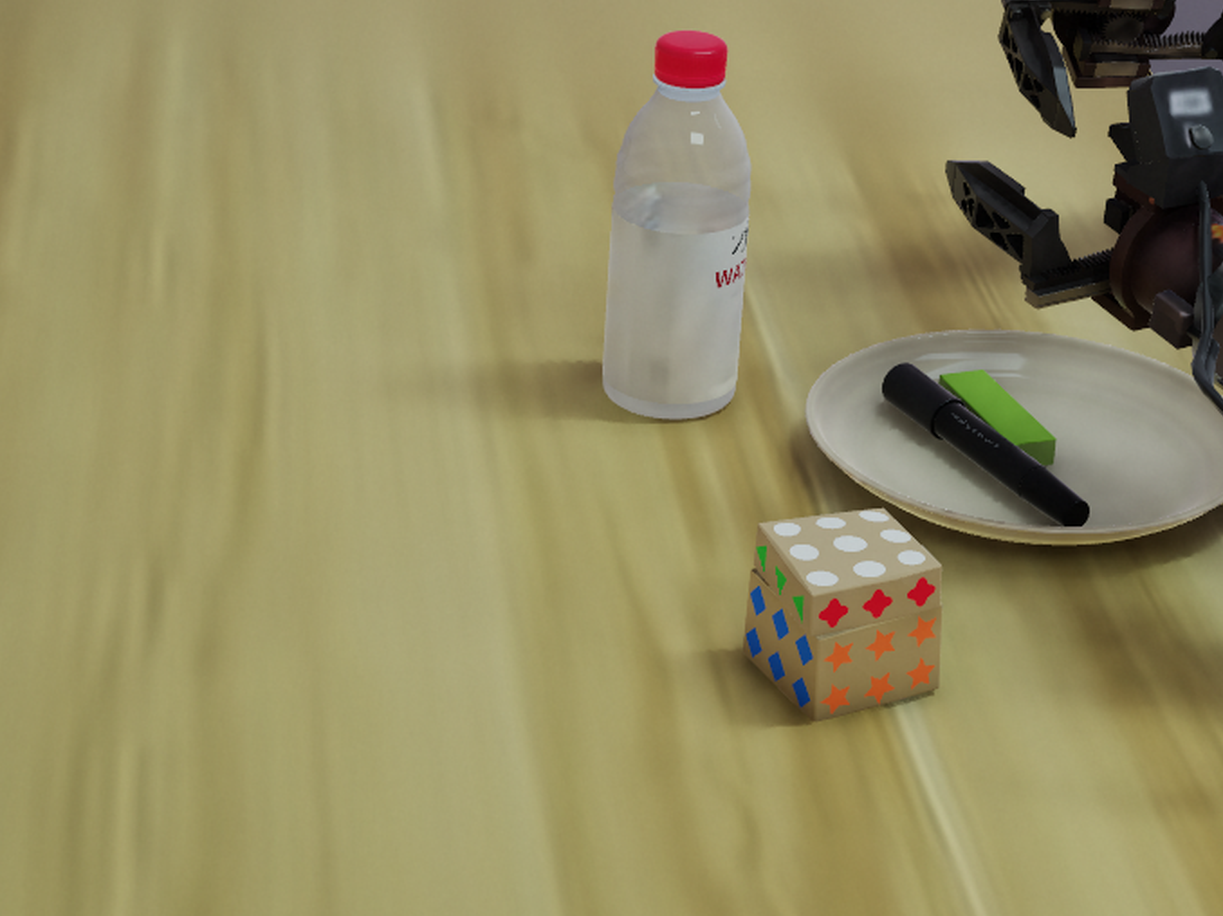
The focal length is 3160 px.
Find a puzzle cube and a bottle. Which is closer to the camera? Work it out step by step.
Puzzle cube: pixel (809, 637), depth ≈ 116.0 cm
Bottle: pixel (695, 368), depth ≈ 138.5 cm
Compare the depths: 116.0 < 138.5
Closer: puzzle cube
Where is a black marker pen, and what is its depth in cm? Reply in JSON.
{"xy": [978, 440], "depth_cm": 135.4}
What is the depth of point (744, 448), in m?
1.374
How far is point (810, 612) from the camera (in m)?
1.152
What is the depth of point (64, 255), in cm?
150.7
